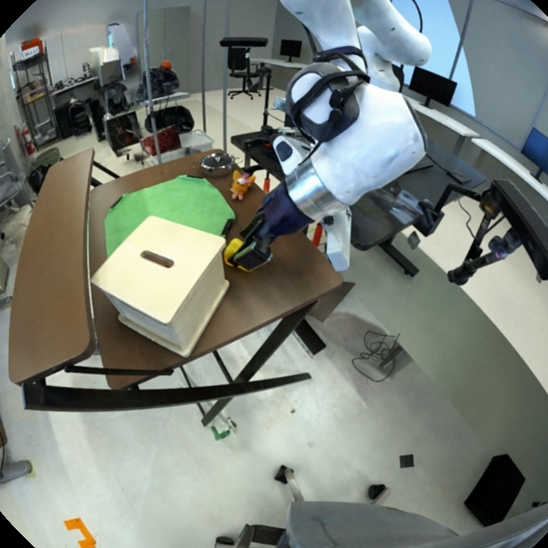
<question>What's the distance to the wooden box @ (174, 325) from the camera position? No need to be exact.</question>
<answer>0.30 m</answer>
<question>Would you say pixel (446, 501) sits under 0.45 m away from the camera?</question>
<answer>Nope</answer>
<question>Give the depth of pixel (148, 330) relative to the camera. No need to be exact.</question>
<answer>0.36 m</answer>
<question>How far is pixel (154, 357) from where the picture was taken? No need to be exact.</question>
<answer>0.35 m</answer>
<question>What depth does the camera see pixel (75, 286) at? No need to be exact.</question>
<answer>0.26 m</answer>
<question>Tell me the distance from the viewpoint to pixel (113, 347). No need to be exact.</question>
<answer>0.35 m</answer>
<question>checking depth order, pixel (150, 490) or pixel (383, 92) nearer the camera?</question>
<answer>Pixel (383, 92)</answer>
<question>Could you work out the distance between pixel (150, 490) and the wooden box @ (174, 325)? No need to be exact.</question>
<answer>0.94 m</answer>
